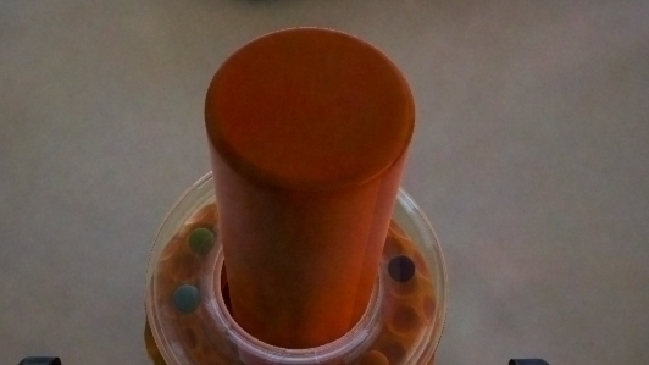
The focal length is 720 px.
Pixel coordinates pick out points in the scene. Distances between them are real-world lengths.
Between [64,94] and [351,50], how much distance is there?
0.27m

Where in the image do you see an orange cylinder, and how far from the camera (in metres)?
(316,238), 0.137 metres

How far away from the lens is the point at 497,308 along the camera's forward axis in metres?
0.32

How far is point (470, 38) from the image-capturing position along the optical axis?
40.7 centimetres

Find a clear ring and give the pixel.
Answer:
(401, 299)

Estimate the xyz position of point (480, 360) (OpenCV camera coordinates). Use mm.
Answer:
(66, 75, 309)

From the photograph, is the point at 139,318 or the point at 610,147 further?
the point at 610,147

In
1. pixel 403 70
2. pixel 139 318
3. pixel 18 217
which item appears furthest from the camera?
pixel 403 70

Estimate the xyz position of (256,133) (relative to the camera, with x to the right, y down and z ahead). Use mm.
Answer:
(-12, -9, 128)

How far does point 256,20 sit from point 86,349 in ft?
0.67

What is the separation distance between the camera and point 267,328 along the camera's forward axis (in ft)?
0.60

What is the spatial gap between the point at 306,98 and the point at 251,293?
2.25 inches

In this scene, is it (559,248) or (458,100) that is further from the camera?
(458,100)

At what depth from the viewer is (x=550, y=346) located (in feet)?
1.03

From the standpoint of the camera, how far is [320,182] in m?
0.12

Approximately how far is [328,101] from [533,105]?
0.28m

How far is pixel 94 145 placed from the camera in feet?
1.17

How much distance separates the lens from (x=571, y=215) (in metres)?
0.35

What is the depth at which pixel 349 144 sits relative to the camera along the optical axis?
0.13m
